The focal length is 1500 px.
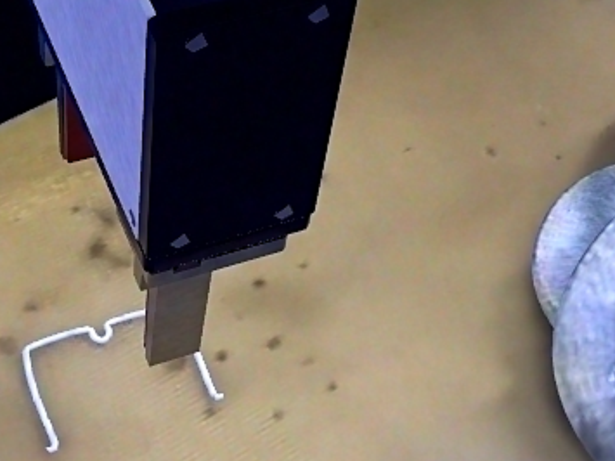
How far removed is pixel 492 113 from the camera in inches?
24.57

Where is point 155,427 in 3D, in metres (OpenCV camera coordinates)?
(-0.053, 0.068, 0.519)

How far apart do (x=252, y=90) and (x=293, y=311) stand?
9.62 inches

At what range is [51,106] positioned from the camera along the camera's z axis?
59.6 centimetres

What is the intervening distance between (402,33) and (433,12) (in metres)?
0.020

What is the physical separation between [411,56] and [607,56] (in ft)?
0.285

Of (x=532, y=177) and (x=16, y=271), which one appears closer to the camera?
(x=16, y=271)

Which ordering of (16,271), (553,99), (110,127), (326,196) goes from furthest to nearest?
1. (553,99)
2. (326,196)
3. (16,271)
4. (110,127)

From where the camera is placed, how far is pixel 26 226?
56.1 cm

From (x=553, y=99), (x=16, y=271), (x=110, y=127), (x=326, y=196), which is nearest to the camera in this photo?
(x=110, y=127)

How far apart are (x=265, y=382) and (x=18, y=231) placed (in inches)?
4.34

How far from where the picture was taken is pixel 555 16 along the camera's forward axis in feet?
2.173

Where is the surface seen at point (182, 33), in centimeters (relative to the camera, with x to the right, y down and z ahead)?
(-2.4, -3.8, 29.3)

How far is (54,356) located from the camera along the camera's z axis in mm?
530

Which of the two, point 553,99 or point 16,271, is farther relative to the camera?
point 553,99

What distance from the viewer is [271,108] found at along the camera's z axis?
0.325m

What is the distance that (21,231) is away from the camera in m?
0.559

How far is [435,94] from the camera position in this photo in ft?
2.054

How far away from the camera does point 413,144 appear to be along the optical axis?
23.96 inches

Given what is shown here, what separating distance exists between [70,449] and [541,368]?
0.571 ft

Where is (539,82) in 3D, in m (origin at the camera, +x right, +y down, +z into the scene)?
(0.098, -0.063, 0.638)

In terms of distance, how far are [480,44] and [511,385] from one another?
0.168 m
